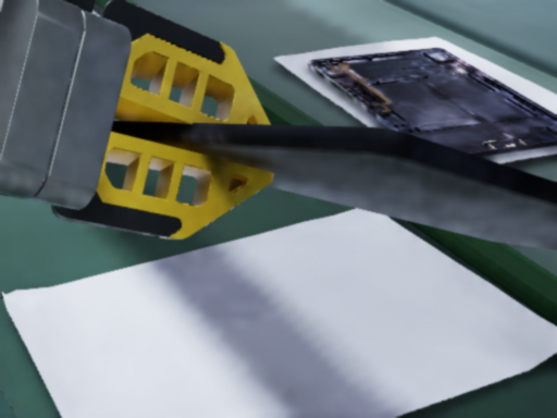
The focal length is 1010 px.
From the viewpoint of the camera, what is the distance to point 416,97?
92.1 centimetres

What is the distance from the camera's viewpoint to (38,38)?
0.201 metres

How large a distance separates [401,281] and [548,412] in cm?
13.7

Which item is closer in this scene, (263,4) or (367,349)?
(367,349)

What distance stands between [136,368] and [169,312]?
56 mm

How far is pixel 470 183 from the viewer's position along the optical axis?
25.3 cm

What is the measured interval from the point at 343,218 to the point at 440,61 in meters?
0.359

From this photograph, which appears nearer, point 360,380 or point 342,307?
point 360,380

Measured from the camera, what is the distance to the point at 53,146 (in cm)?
20.6

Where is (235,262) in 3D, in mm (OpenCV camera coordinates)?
(-27, 34, 645)

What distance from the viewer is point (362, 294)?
62.0cm

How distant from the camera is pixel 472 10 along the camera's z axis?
46.56 inches

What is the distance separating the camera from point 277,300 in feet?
1.994

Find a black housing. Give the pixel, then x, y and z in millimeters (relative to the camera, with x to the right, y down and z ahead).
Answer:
[378, 83], at (93, -118, 948)

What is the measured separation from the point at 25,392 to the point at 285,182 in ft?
0.759

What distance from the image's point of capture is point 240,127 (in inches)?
10.64

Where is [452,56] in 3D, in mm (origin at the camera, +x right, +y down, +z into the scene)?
(175, -155, 1021)

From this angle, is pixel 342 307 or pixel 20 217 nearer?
pixel 342 307
